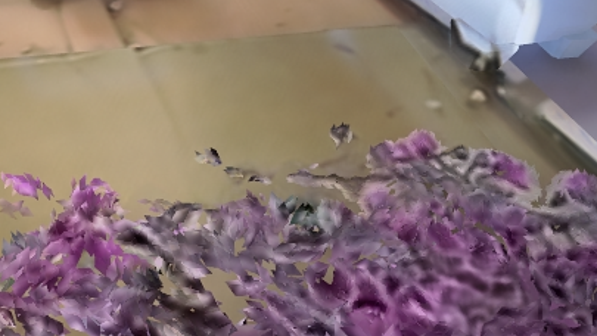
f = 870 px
(1) From this vantage point, how far off is pixel (42, 320)? (in inches)
Solution: 5.4
(2) How far is pixel (329, 170) away from pixel (65, 189)? (in inches)
Solution: 3.0
(3) In terms of distance to the camera, which is greater: pixel (65, 189) or pixel (120, 227)?
Solution: pixel (65, 189)
(4) In three-dimensional space, how far apart are pixel (96, 246) and pixel (140, 254)? (in inches)
Solution: 0.9
